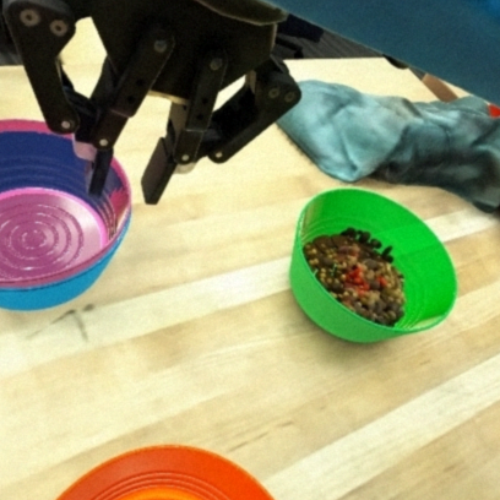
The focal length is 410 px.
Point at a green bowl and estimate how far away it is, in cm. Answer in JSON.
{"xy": [363, 213], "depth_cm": 32.7}
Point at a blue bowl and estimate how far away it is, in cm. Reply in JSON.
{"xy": [54, 293], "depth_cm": 22.2}
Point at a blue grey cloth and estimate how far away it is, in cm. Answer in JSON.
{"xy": [329, 137], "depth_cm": 39.5}
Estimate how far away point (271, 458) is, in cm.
23.8
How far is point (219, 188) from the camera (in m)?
0.348
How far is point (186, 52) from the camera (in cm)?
17.5
